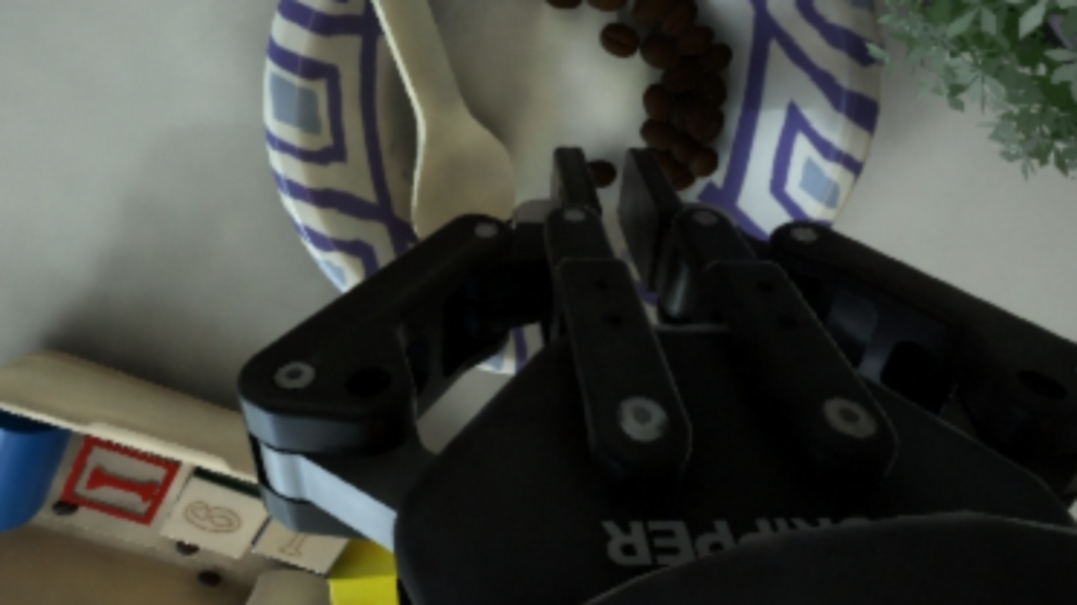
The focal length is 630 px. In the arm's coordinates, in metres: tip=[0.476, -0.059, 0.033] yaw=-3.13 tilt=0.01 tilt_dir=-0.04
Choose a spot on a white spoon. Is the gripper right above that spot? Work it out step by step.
White spoon: pixel (444, 154)
Going straight down, the gripper lands at: (585, 147)
Offset right in the picture ≈ -0.042 m
Offset up in the picture ≈ 0.003 m
Picture right, in the arm's axes = (cos(yaw), sin(yaw)) = (cos(-3.13), sin(-3.13)) = (-1.000, -0.012)
Picture up, in the arm's axes = (-sin(yaw), cos(yaw)) = (0.012, -1.000)
Move = offset right × picture right + offset up × picture up = -0.042 × (-1.000, -0.012) + 0.003 × (0.012, -1.000) = (0.042, -0.002) m
Target = tip + move = (0.476, -0.059) + (0.042, -0.002) = (0.518, -0.061) m
Distance to move = √(0.042² + (-0.002)²) = 0.042 m
Lined up (within 0.02 m)? 0.042 ≥ 0.02, so no
